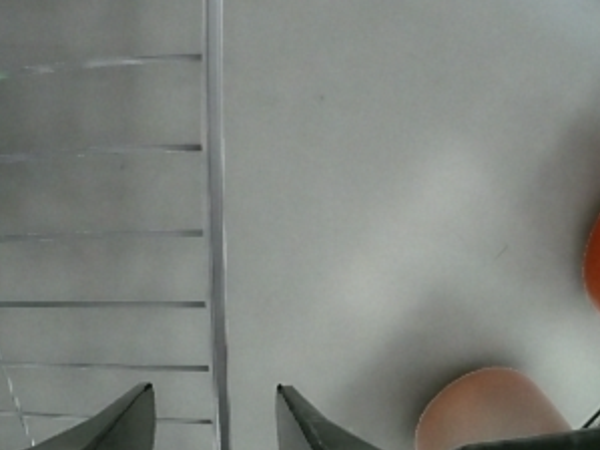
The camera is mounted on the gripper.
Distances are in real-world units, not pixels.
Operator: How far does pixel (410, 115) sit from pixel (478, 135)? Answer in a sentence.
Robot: From pixel (478, 135) to pixel (410, 115) it is 3.4 cm.
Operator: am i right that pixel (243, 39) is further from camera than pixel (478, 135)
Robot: no
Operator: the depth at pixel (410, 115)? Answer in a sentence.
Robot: The depth of pixel (410, 115) is 18.7 cm.
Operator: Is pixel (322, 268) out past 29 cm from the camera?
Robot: no
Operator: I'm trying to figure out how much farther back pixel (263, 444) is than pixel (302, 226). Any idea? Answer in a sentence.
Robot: Pixel (263, 444) is more remote from the camera than pixel (302, 226) by 4.2 cm.
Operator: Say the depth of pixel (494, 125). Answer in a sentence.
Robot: Pixel (494, 125) is at a depth of 19.3 cm.
